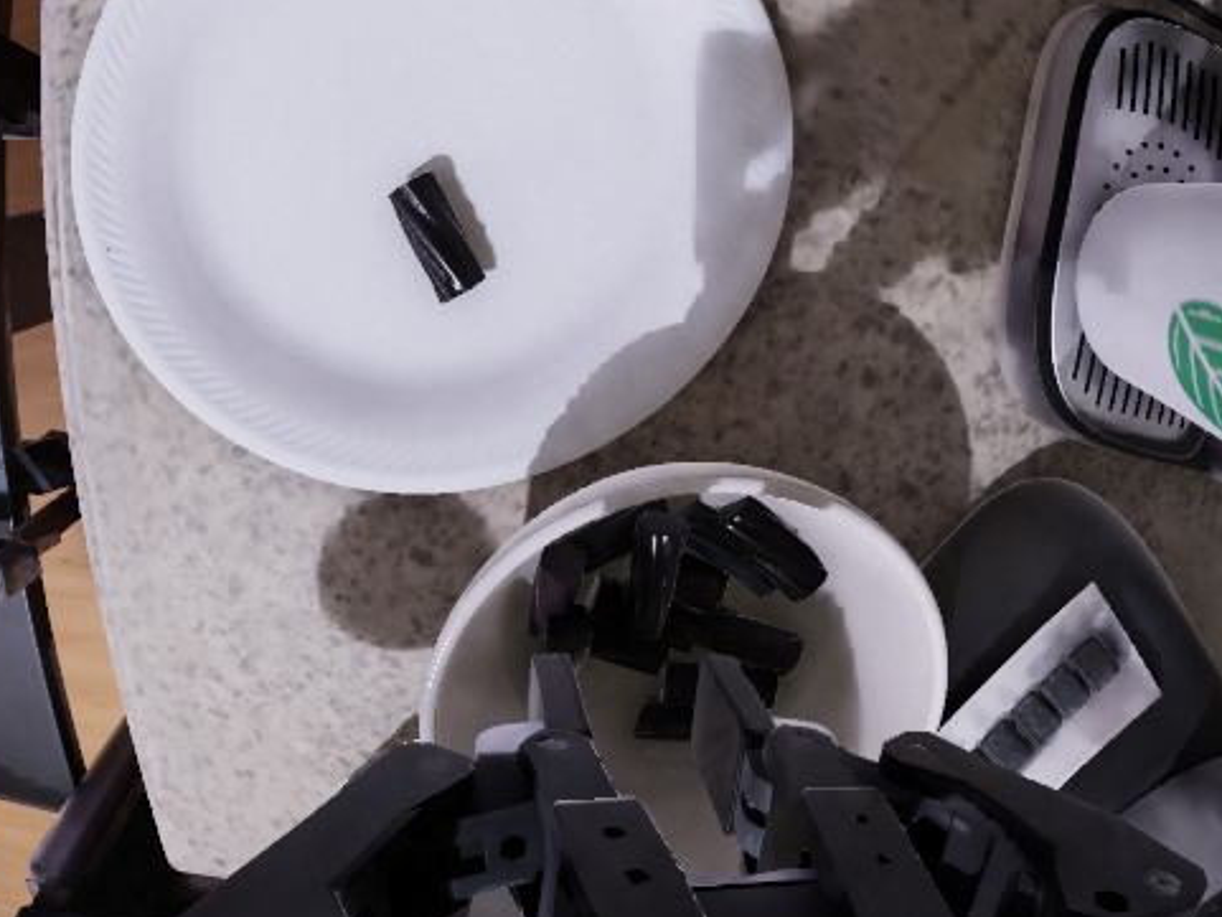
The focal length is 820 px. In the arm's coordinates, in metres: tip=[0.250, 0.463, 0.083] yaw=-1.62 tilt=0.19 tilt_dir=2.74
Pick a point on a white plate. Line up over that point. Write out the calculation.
White plate: pixel (227, 184)
Spot straight below the gripper: (594, 515)
Error right in the picture: about -0.122 m
Error up in the picture: about 0.102 m
Picture right, in the arm's axes = (cos(yaw), sin(yaw)) = (cos(-1.62), sin(-1.62)) = (-0.049, -0.999)
Picture up, in the arm's axes = (-sin(yaw), cos(yaw)) = (0.999, -0.049)
Move = error right * picture right + error up * picture up = -0.122 * (-0.049, -0.999) + 0.102 * (0.999, -0.049) = (0.108, 0.117) m
Goal = tip + move = (0.250, 0.463) + (0.108, 0.117) = (0.358, 0.580) m
Length of the move = sqrt(0.108^2 + 0.117^2) = 0.159 m
Lined up already (within 0.02 m)? 0.159 >= 0.02, so no
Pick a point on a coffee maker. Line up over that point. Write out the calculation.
Coffee maker: pixel (1058, 57)
Spot straight below the gripper: (594, 515)
Error right in the picture: about 0.152 m
Error up in the picture: about 0.175 m
Picture right, in the arm's axes = (cos(yaw), sin(yaw)) = (cos(-1.62), sin(-1.62)) = (-0.049, -0.999)
Picture up, in the arm's axes = (-sin(yaw), cos(yaw)) = (0.999, -0.049)
Move = error right * picture right + error up * picture up = 0.152 * (-0.049, -0.999) + 0.175 * (0.999, -0.049) = (0.167, -0.160) m
Goal = tip + move = (0.250, 0.463) + (0.167, -0.160) = (0.417, 0.303) m
Length of the move = sqrt(0.167^2 + (-0.160)^2) = 0.231 m
Lined up already (within 0.02 m)? 0.231 >= 0.02, so no
